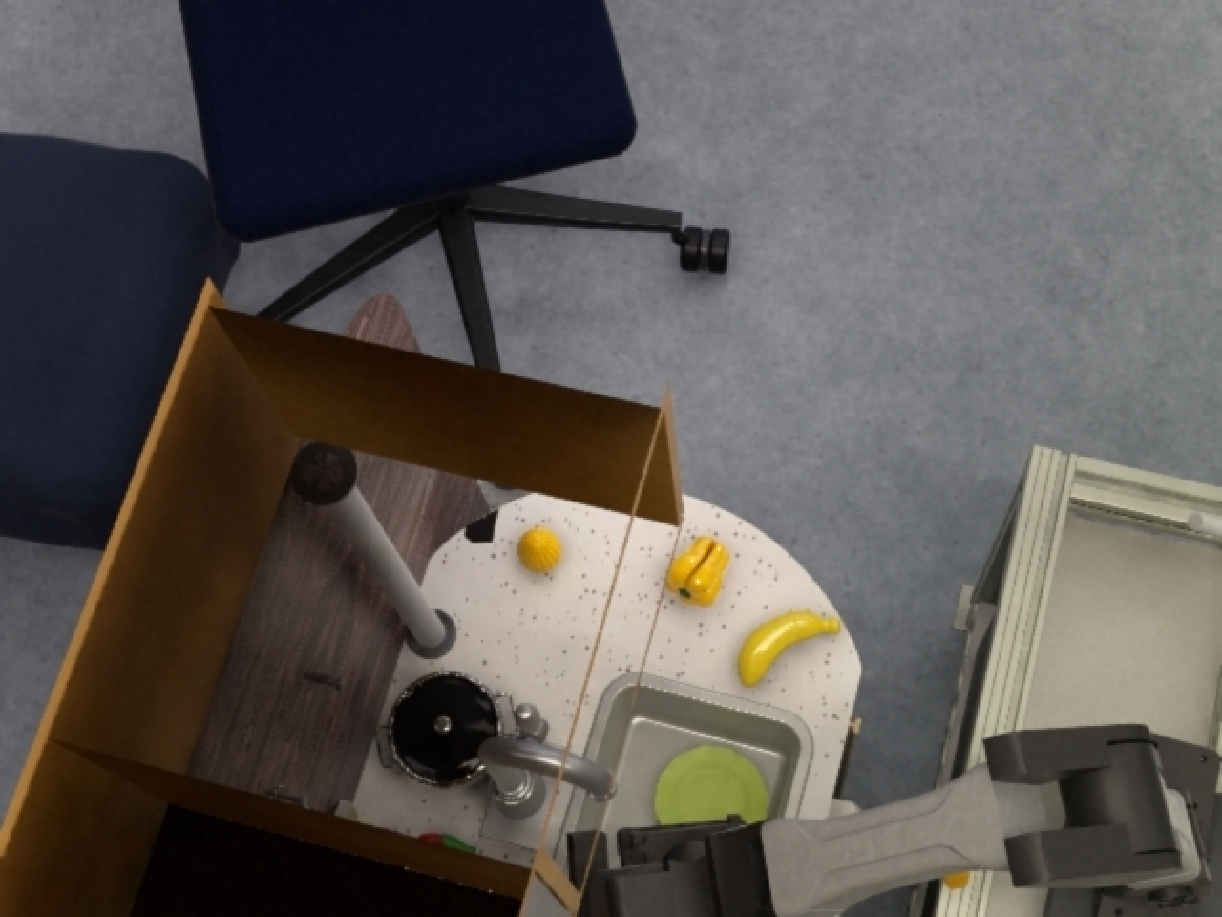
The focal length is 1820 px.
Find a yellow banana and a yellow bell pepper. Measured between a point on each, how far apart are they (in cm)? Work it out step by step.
Yellow banana: pixel (764, 642), depth ≈ 154.6 cm
Yellow bell pepper: pixel (707, 558), depth ≈ 156.6 cm
Offset in the image plane ≈ 8.5 cm
Depth offset = 156.6 - 154.6 = 2.0 cm
Total distance = √(offset in the image plane² + depth offset²) = √(8.5² + 2.0²) = 8.7 cm
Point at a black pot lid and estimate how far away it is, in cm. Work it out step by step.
Position in the image: (426, 728)
Edges: (416, 779), (470, 676)
Apparent size = √((470 - 416)² + (779 - 676)²) = 116 px
Physical size ≈ 9.7 cm
Depth = focal length · physical size / apparent size = 1820 · 9.7 / 116 = 152.2 cm
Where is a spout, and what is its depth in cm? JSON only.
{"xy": [499, 749], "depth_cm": 133.3}
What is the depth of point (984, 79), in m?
2.384
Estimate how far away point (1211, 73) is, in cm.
236.3
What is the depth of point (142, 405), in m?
2.077
